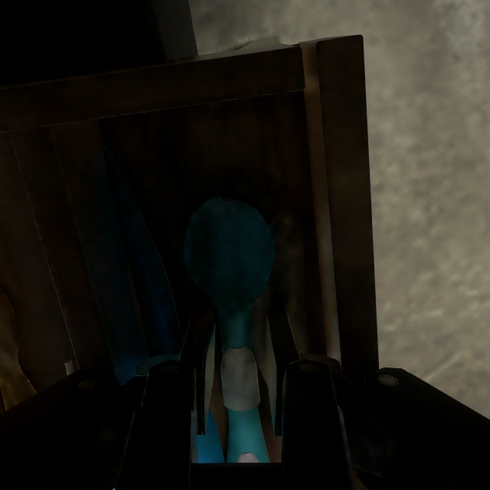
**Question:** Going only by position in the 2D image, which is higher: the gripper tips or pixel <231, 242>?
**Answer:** pixel <231, 242>

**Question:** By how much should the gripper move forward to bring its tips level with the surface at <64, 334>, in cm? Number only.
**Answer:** 0.7

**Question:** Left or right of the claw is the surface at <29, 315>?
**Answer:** left

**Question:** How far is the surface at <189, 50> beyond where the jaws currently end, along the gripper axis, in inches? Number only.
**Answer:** 1.0

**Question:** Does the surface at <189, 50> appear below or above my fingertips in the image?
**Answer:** above

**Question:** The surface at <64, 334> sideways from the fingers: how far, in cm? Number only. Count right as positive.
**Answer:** -6.1

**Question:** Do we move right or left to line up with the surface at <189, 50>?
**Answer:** left

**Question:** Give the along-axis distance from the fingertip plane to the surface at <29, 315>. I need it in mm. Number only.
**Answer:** 6

